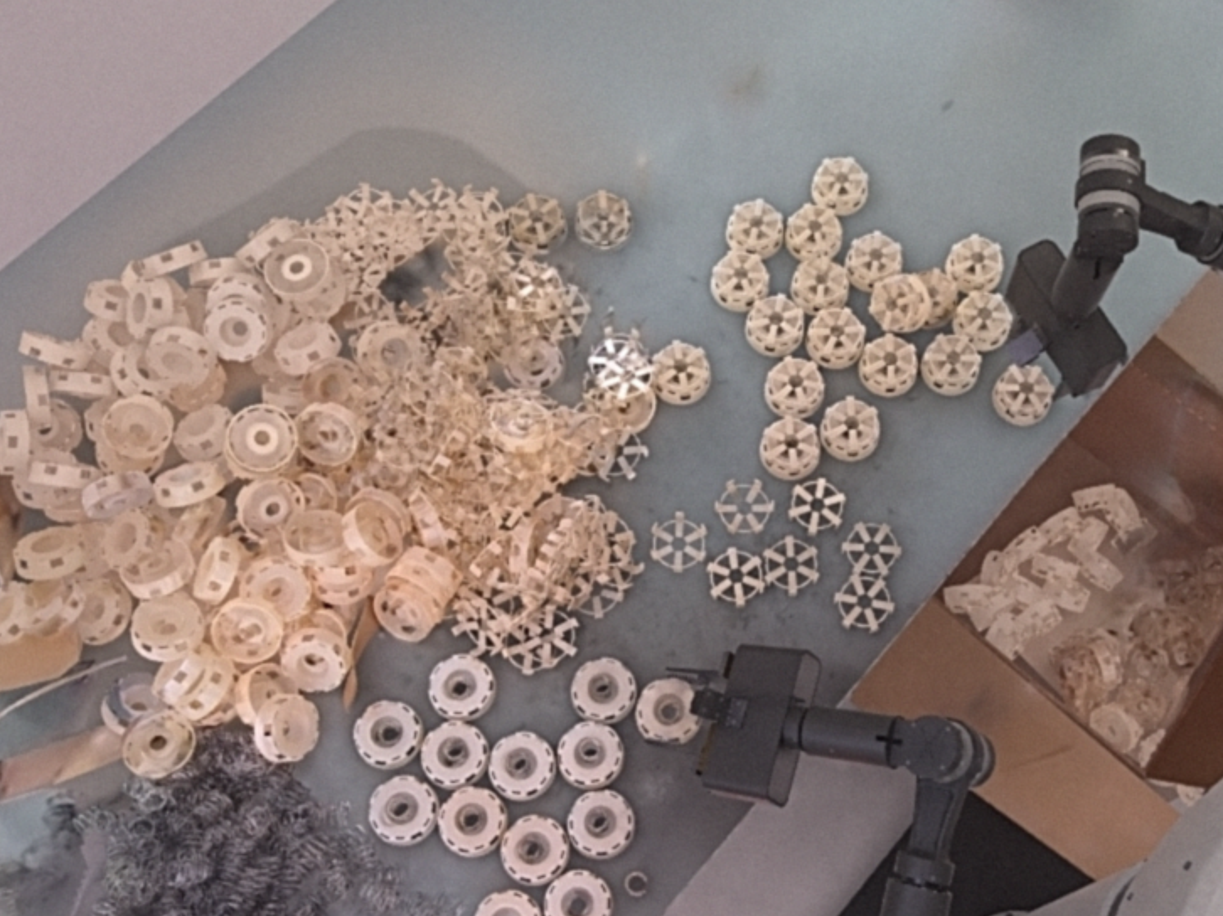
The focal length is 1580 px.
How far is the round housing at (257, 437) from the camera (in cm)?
151.2
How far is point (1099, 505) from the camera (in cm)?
239.0
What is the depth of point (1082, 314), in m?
1.550
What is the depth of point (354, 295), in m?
1.746
